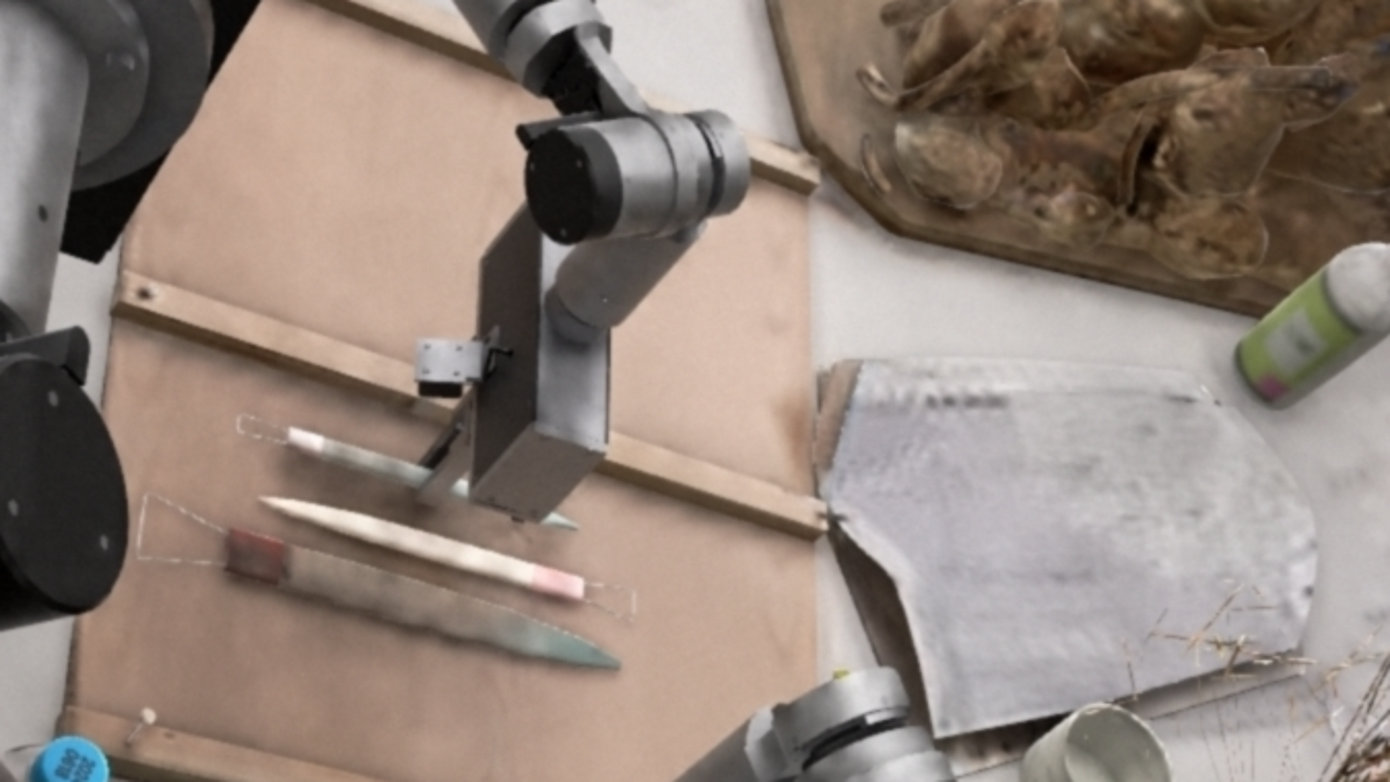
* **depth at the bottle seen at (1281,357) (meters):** 2.0
